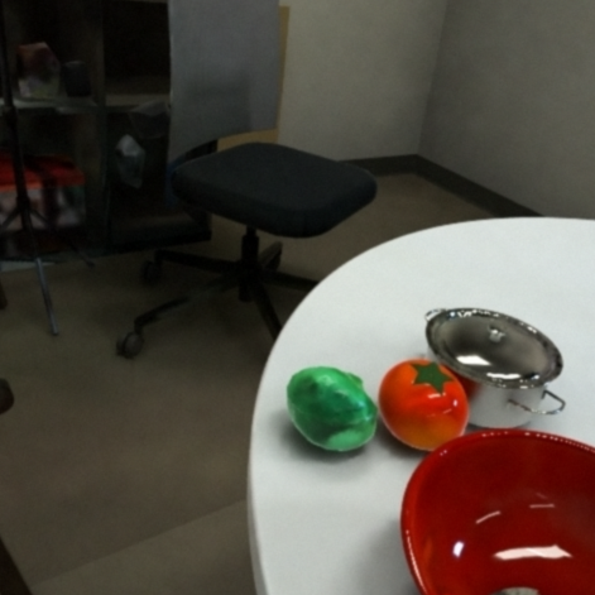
estimated depth of the stand at column 22, row 200 = 1712 mm
far object the green toy vegetable at column 317, row 404 vs the point at column 380, row 264 = The point at column 380, row 264
depth of the silver cookware at column 480, row 350 = 435 mm
farther from viewpoint the point at column 298, row 211 vs the red-orange toy vegetable at column 407, row 408 = The point at column 298, row 211
